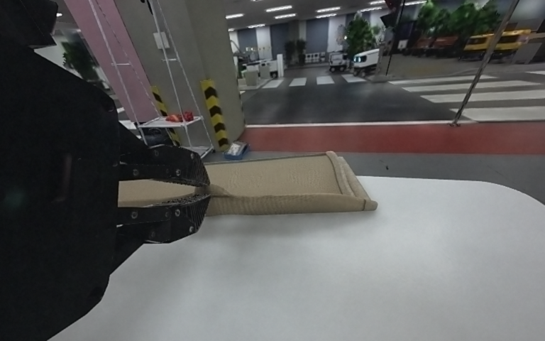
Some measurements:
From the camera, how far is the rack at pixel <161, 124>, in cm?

178.6 centimeters

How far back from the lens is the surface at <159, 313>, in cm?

14.6 centimeters

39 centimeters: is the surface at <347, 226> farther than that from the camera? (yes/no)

No

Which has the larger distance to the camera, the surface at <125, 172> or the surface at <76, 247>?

The surface at <125, 172>

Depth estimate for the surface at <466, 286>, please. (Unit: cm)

14.2 centimeters

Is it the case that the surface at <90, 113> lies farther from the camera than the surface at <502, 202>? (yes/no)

No

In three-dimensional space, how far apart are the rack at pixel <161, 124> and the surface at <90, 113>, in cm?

207.8 centimeters

